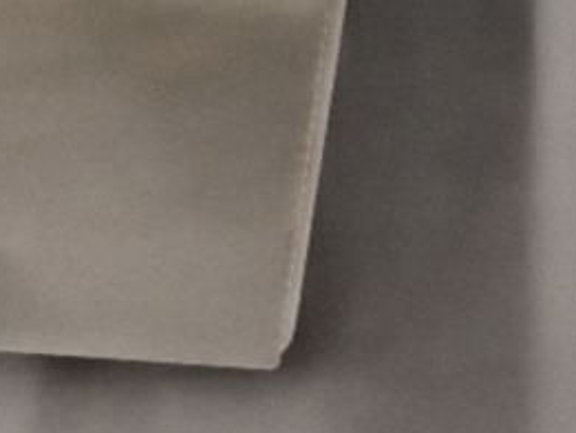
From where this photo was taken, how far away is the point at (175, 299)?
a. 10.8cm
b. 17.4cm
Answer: a
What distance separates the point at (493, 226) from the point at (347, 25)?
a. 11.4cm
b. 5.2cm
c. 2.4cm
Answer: c
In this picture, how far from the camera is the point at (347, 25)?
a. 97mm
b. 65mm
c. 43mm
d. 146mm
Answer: d
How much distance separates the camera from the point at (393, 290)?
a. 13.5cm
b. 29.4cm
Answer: a
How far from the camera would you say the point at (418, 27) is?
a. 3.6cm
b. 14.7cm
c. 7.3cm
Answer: b
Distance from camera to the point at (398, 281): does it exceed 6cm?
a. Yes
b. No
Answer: a
